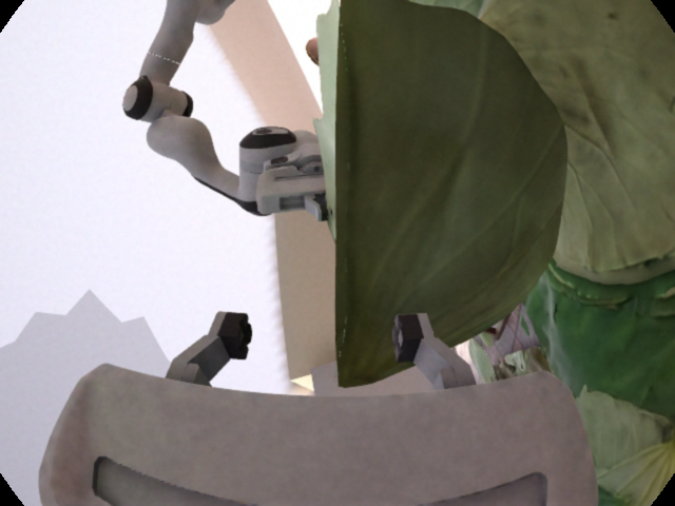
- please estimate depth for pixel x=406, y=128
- 0.13 m or so.
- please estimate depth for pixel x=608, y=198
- 0.20 m or so.
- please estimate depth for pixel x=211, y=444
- 0.06 m or so.
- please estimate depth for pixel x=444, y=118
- 0.13 m or so.
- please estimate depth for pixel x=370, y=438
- 0.07 m or so.
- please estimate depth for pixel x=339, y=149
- 0.14 m or so.
